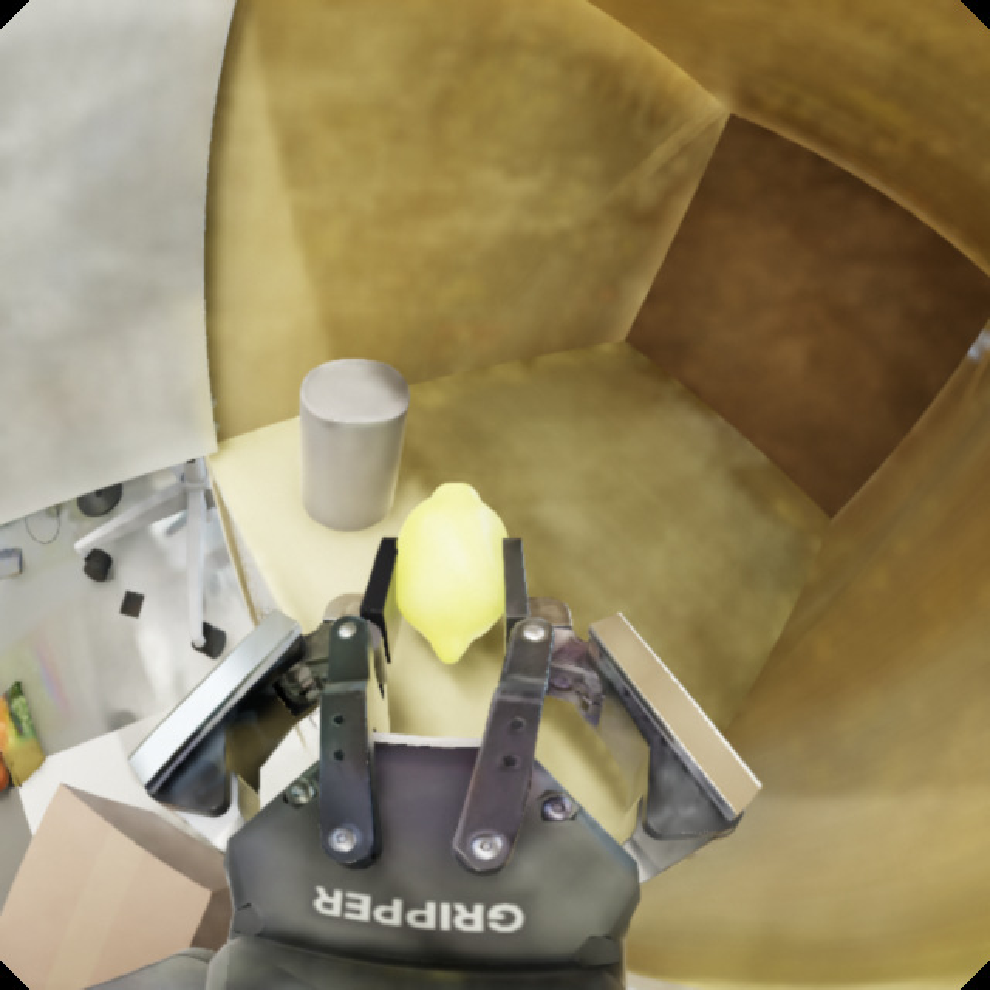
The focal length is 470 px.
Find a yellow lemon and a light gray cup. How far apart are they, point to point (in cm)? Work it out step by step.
Yellow lemon: pixel (449, 587), depth: about 13.1 cm
Light gray cup: pixel (370, 443), depth: about 16.3 cm
Gap in the image plane: about 5.5 cm
Depth gap = 16.3 - 13.1 = 3.2 cm
Distance = sqrt(gap in the image plane^2 + depth gap^2) = sqrt(5.5^2 + 3.2^2) = 6.4 cm
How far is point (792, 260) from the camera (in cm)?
28.5
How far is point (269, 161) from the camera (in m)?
0.130
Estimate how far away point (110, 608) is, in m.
0.746
